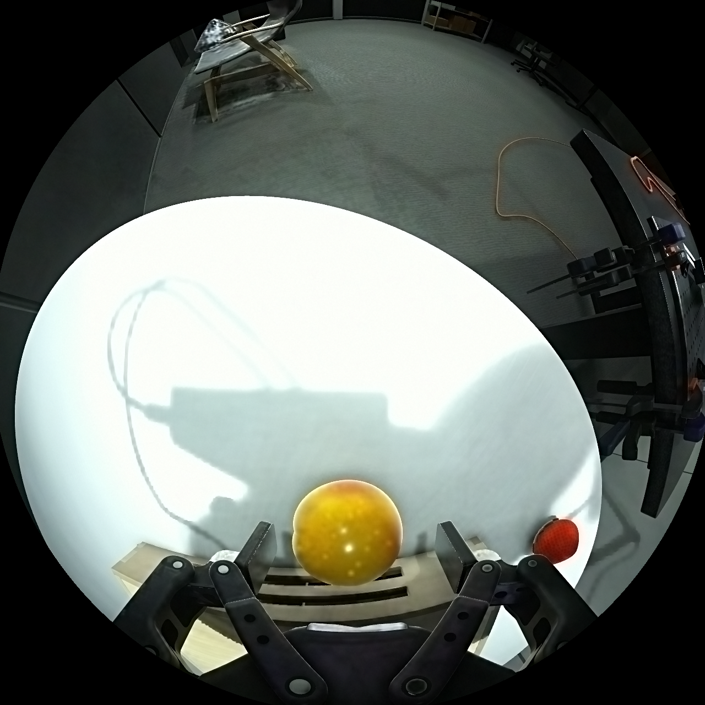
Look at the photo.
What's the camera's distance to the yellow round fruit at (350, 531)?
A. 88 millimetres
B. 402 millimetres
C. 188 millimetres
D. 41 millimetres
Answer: A
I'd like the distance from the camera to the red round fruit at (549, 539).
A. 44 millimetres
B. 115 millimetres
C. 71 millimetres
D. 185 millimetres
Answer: B
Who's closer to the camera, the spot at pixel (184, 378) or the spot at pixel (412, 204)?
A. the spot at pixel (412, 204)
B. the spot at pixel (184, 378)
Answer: B
